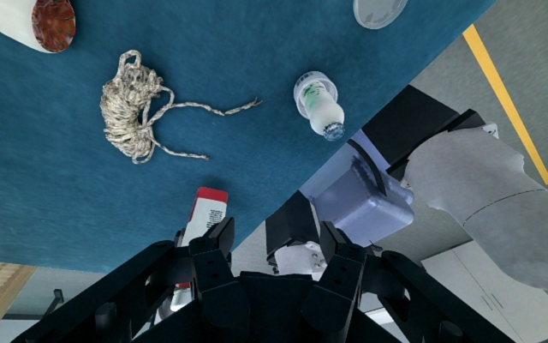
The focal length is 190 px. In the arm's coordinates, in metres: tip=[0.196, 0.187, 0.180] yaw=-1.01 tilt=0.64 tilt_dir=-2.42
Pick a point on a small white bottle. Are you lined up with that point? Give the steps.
Small white bottle: pixel (314, 95)
Where the gripper would land if lowered vertically: (265, 110)
Gap right in the image ≈ 0.058 m
Gap up in the image ≈ 0.047 m
Image right, in the arm's axes = (cos(yaw), sin(yaw)) = (cos(-1.01), sin(-1.01)) = (0.532, -0.847)
Image up, in the arm's axes = (-sin(yaw), cos(yaw)) = (0.847, 0.532)
Move = gap right × image right + gap up × image up = 0.058 × (0.532, -0.847) + 0.047 × (0.847, 0.532) = (0.071, -0.024) m
New position = tip + move = (0.196, 0.187) + (0.071, -0.024) = (0.267, 0.163) m
Distance to move = √(0.071² + (-0.024)²) = 0.075 m
Lined up (within 0.02 m)? 0.075 ≥ 0.02, so no
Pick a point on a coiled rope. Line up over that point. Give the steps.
Coiled rope: pixel (134, 89)
Where the gripper would land if lowered vertically: (265, 110)
Gap right in the image ≈ -0.162 m
Gap up in the image ≈ 0.049 m
Image right, in the arm's axes = (cos(yaw), sin(yaw)) = (cos(-1.01), sin(-1.01)) = (0.532, -0.847)
Image up, in the arm's axes = (-sin(yaw), cos(yaw)) = (0.847, 0.532)
Move = gap right × image right + gap up × image up = -0.162 × (0.532, -0.847) + 0.049 × (0.847, 0.532) = (-0.045, 0.163) m
New position = tip + move = (0.196, 0.187) + (-0.045, 0.163) = (0.151, 0.350) m
Distance to move = √((-0.045)² + 0.163²) = 0.169 m
Lined up before the move (within 0.02 m)? 0.169 ≥ 0.02, so no
